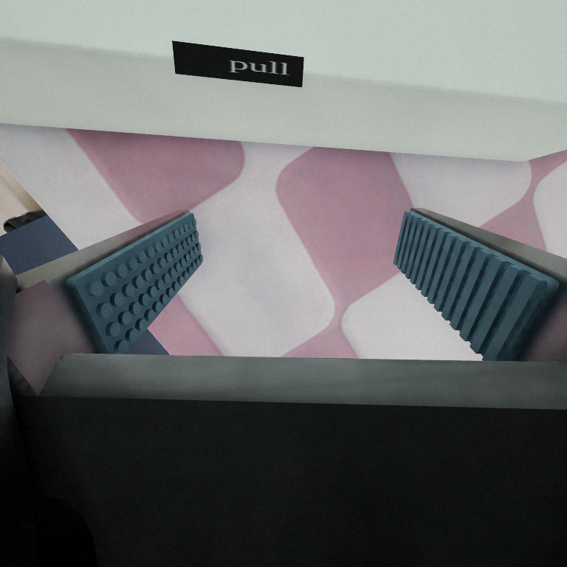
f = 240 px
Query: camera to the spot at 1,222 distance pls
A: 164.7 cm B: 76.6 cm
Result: B
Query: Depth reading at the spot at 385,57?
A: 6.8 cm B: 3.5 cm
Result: A
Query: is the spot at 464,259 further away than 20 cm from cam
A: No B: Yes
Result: A
